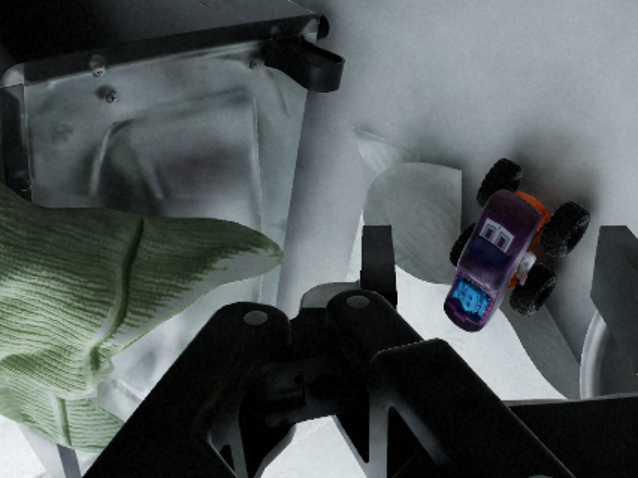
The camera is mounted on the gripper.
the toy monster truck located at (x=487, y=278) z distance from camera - 29 cm
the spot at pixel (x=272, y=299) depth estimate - 47 cm
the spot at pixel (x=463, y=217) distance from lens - 36 cm
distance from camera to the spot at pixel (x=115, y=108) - 29 cm
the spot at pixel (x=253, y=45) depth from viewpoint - 33 cm
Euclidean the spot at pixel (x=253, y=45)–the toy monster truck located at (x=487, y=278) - 17 cm
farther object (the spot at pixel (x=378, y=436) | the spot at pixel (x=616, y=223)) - the spot at pixel (x=616, y=223)
